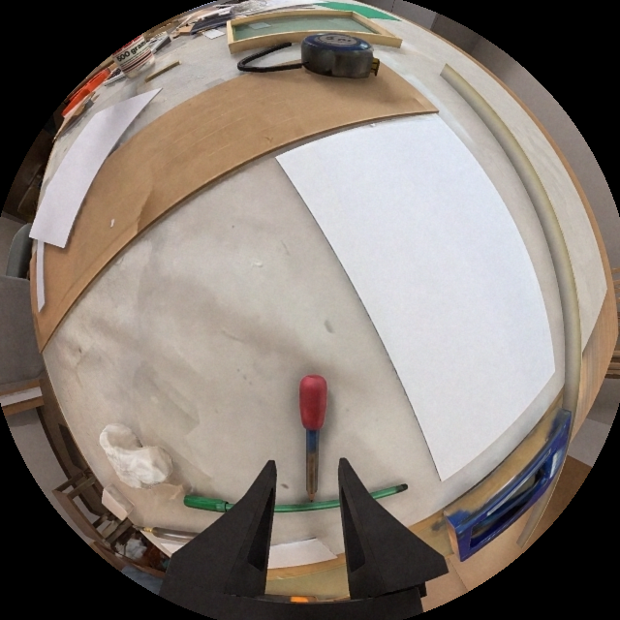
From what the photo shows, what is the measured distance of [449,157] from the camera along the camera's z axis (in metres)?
0.123

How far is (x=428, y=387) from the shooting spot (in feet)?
0.382

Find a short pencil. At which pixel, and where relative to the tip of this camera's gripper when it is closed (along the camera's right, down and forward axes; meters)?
(311,448), offset (0.002, -0.005, 0.010)

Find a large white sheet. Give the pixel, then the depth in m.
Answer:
[446, 230], 0.120 m

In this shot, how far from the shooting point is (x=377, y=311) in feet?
0.388

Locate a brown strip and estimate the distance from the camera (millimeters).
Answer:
(310,104), 124 millimeters

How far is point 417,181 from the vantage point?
12.2 centimetres

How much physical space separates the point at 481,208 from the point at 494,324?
8.7 centimetres

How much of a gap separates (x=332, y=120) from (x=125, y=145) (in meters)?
0.203

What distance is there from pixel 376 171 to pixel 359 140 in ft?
0.099

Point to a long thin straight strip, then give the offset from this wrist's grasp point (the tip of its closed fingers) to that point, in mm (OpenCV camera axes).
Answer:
(521, 171), offset (218, -224, 22)

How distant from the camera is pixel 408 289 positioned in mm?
119

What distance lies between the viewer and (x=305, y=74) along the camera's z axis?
12.6 centimetres

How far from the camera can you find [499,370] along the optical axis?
0.384ft

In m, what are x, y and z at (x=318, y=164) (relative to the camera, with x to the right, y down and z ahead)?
(0.005, -0.093, 0.122)

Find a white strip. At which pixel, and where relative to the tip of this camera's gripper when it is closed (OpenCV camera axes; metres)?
(289,558), offset (-0.017, 0.143, 0.012)

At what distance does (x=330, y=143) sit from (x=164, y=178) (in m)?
0.124

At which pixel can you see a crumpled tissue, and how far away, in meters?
(142, 461), 0.091 meters

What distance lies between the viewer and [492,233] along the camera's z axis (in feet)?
0.396

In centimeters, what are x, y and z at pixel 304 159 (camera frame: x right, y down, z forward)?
(-0.3, -9.8, 12.2)
